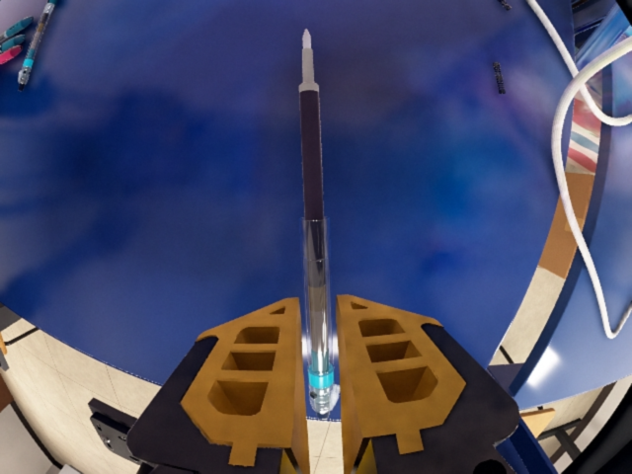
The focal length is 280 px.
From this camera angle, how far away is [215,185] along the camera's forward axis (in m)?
0.139

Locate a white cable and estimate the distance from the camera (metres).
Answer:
(564, 105), 0.095 metres

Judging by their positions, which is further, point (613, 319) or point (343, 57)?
point (613, 319)

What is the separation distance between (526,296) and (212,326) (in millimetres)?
1237

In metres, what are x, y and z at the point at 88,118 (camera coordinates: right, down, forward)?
(-0.153, -0.080, 0.129)

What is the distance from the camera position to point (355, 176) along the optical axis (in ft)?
0.449

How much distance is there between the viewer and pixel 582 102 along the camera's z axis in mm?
272

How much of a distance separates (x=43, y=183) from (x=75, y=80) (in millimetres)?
83

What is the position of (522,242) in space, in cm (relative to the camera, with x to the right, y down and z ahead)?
(13.2, 0.3, 14.2)

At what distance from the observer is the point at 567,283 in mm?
158

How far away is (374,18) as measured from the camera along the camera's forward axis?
0.116 meters

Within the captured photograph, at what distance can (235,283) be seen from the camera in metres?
0.152

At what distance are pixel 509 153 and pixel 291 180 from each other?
128 mm

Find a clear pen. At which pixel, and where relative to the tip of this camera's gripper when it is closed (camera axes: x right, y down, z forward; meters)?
[310, 136], offset (-0.002, -0.052, -0.019)

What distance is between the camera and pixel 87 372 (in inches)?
43.29

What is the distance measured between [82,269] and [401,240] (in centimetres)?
22.2

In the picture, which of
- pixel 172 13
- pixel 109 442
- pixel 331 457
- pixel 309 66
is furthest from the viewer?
pixel 331 457

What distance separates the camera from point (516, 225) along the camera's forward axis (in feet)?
0.459

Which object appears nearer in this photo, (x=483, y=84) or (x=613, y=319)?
(x=483, y=84)
